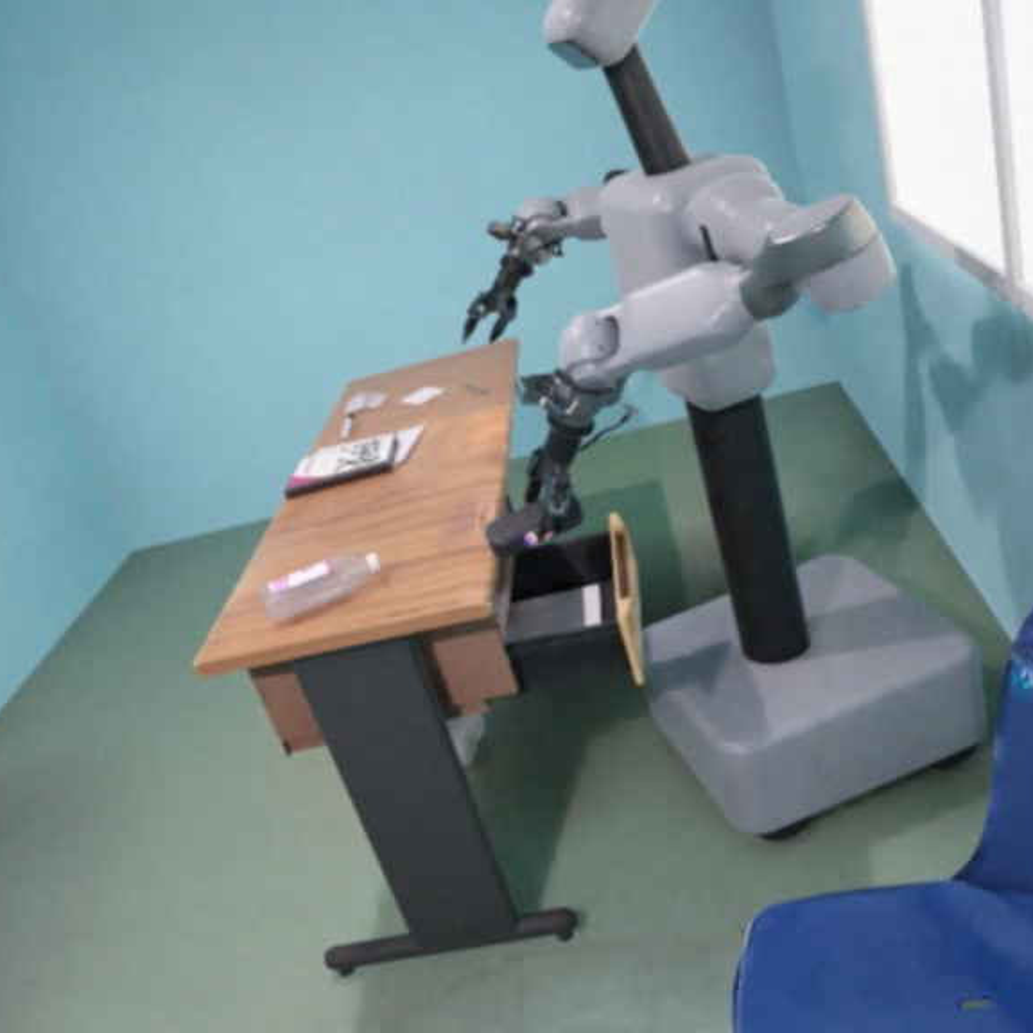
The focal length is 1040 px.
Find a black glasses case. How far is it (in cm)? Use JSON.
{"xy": [515, 529], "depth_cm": 155.1}
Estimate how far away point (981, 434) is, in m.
2.05
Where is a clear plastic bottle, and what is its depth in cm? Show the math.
Position in the image: (329, 585)
Endpoints: (263, 605), (369, 564)
Size in the image = sqrt((369 - 263)^2 + (605 - 564)^2) = 114 px
Actual size: about 17.8 cm
Distance = focal length * actual size / size in the image = 1040 * 17.8 / 114 = 162.4 cm
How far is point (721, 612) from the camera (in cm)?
216.8
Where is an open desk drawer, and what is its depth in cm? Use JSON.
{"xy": [589, 564], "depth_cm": 196.9}
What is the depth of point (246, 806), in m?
2.50
